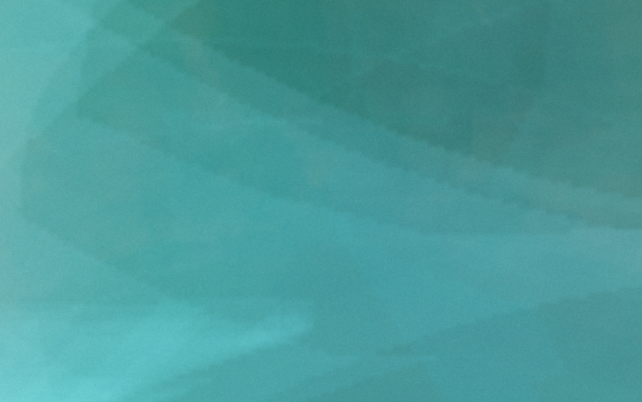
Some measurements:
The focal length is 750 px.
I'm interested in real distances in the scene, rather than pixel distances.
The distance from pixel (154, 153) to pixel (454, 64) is 2.5cm.
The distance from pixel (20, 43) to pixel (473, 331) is 4.6cm.
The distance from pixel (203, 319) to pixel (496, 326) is 2.7cm.
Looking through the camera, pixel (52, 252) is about 6.5cm away.
